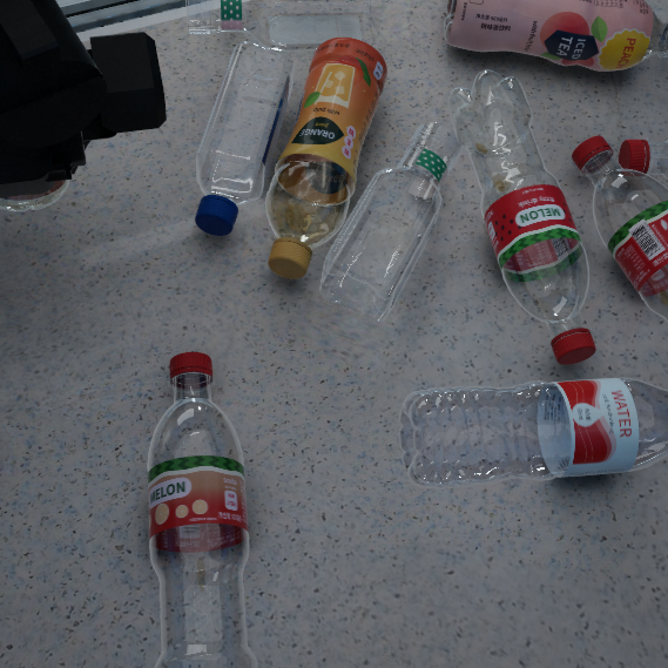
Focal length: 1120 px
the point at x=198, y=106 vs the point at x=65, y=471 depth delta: 15 cm
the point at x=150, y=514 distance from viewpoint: 71 cm
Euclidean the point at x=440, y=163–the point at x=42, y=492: 38 cm
